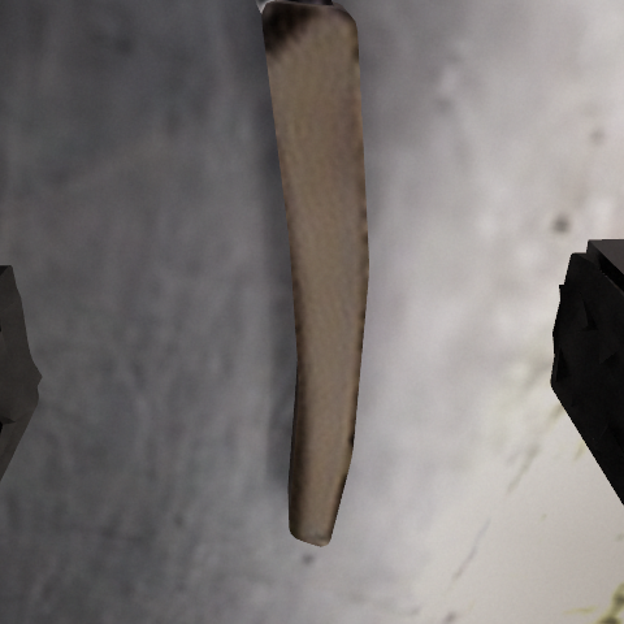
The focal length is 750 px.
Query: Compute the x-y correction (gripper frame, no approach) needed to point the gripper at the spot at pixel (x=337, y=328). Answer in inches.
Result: 0.2 in to the right and 0.6 in down
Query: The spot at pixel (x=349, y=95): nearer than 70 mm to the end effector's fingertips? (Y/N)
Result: Y
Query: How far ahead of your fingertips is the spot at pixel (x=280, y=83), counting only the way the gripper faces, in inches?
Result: around 1.0 in
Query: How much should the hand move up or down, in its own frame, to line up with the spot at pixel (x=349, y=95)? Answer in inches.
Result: 0.7 in up
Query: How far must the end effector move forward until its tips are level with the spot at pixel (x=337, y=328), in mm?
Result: around 26 mm
